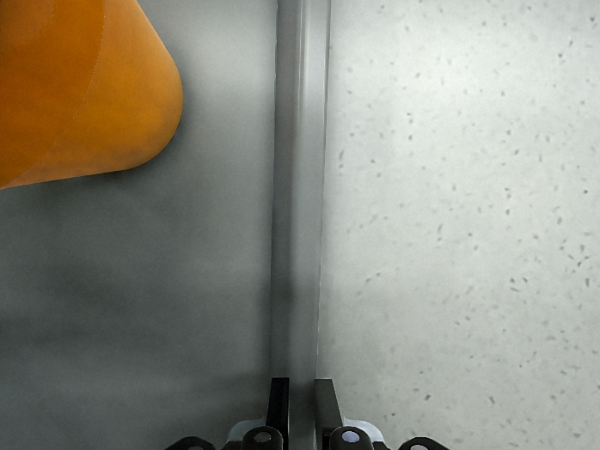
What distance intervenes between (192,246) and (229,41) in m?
0.085

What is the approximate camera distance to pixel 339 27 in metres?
0.154

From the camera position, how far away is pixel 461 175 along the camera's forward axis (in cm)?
16.2

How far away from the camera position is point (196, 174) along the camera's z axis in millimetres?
155

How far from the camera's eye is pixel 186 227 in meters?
0.157

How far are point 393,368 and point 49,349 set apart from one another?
0.504 feet

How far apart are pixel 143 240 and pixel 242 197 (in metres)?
0.046

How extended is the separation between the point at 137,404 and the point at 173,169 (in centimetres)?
10.6

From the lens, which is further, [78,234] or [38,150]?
[78,234]

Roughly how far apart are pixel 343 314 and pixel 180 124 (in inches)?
4.26

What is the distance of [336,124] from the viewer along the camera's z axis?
15.8 cm

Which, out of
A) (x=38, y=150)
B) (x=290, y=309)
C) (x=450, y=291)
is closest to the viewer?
(x=38, y=150)

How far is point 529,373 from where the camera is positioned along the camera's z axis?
17.2 centimetres

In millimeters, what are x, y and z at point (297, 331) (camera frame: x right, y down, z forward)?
(-1, 42, 146)

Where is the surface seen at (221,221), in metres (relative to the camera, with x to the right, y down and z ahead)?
(-0.034, -0.001, 0.157)

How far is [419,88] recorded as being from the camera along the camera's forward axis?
0.516ft

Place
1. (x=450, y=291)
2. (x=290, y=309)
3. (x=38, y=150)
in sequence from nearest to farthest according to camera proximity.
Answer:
(x=38, y=150) < (x=290, y=309) < (x=450, y=291)

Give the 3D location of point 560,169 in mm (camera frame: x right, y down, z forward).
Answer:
(112, -24, 163)

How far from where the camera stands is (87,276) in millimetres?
158

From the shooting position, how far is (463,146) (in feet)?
0.526

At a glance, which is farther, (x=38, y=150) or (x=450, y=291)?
(x=450, y=291)

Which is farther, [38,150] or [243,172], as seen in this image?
[243,172]

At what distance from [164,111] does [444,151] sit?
114mm
